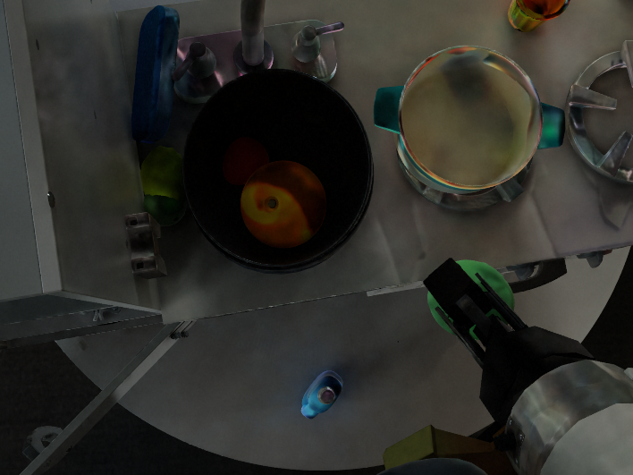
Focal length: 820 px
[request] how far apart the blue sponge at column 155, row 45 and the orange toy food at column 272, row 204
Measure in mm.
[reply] 175
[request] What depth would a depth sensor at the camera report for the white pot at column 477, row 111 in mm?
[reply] 768
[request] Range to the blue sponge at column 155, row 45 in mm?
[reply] 722
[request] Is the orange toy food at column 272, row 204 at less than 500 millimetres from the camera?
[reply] no
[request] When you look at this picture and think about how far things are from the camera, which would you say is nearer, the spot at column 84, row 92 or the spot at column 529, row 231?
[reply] spot at column 84, row 92
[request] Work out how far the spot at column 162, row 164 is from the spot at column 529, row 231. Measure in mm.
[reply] 352
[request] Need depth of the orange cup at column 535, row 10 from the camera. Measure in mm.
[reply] 811
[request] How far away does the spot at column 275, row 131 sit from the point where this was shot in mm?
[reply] 767
